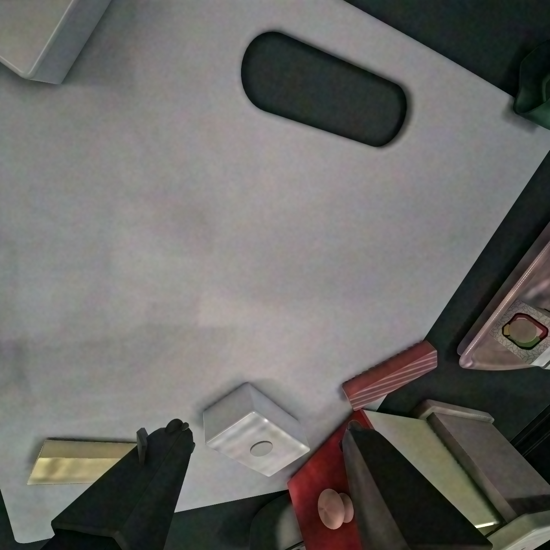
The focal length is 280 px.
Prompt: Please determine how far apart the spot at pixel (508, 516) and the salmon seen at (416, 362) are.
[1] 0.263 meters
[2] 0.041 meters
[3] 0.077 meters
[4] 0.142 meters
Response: [4]

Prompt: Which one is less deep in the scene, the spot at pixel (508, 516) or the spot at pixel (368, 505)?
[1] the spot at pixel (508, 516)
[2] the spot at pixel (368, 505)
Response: [2]

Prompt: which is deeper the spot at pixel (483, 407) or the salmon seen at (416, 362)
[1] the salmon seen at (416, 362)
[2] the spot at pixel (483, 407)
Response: [2]

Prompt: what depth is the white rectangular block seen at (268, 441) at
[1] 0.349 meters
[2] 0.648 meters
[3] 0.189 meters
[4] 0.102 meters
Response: [3]

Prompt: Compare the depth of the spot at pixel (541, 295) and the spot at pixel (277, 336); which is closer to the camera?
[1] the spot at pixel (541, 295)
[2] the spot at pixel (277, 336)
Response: [2]

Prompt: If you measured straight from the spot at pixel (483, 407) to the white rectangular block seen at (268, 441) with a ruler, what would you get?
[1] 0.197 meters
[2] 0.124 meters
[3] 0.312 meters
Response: [3]

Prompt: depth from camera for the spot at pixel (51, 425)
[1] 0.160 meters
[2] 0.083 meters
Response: [1]

